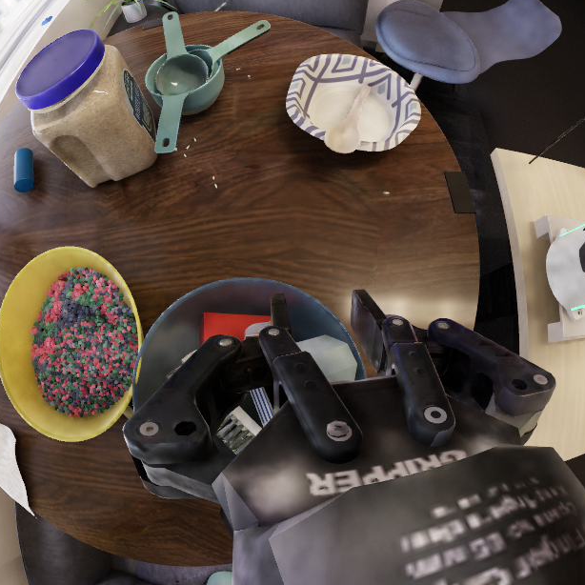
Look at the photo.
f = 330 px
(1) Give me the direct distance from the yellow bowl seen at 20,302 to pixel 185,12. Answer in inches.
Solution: About 62.8 in
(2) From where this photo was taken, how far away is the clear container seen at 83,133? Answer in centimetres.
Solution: About 23.2 cm
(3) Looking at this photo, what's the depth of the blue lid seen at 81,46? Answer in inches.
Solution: About 7.3 in
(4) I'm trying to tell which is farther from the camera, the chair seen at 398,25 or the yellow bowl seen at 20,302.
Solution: The chair
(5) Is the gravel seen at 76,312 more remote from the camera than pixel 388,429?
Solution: Yep
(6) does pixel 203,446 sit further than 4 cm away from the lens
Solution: Yep
